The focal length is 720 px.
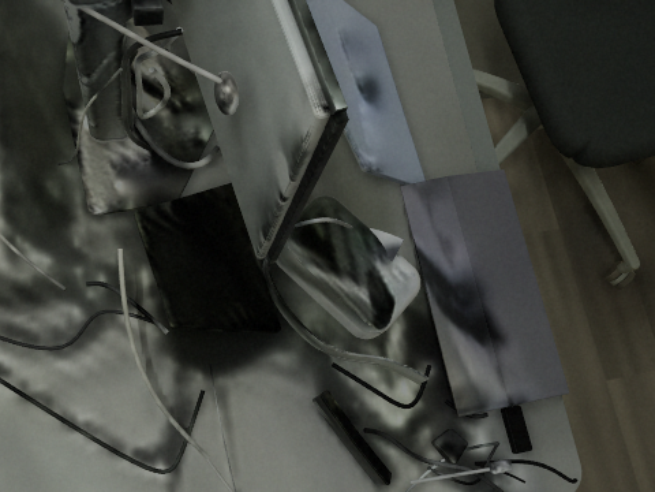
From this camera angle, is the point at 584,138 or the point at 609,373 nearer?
the point at 584,138

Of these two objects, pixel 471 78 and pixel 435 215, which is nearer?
pixel 435 215

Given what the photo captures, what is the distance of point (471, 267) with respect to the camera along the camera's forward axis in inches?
36.59

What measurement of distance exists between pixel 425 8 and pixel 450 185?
31.2 centimetres

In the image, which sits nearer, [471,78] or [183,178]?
[183,178]

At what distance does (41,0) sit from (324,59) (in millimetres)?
637

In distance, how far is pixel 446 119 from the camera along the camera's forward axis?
1050mm

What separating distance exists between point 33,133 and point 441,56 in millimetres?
587

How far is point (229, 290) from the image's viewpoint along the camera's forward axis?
0.89m

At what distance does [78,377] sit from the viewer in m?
0.84

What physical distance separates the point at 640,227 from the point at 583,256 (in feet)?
0.64

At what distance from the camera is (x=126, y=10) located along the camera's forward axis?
676 millimetres

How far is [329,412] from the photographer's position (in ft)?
2.80

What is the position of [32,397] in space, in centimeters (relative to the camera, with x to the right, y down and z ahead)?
(-34.2, 17.5, 82.4)

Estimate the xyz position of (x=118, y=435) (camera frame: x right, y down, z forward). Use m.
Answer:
(-0.244, 0.220, 0.832)

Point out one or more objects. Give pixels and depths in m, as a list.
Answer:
- flat grey box (466, 309): 0.916 m
- small black block (521, 443): 0.919 m
- flat black box (235, 297): 0.889 m

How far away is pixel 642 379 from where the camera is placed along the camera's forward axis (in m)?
1.80

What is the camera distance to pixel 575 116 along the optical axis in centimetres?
143.7
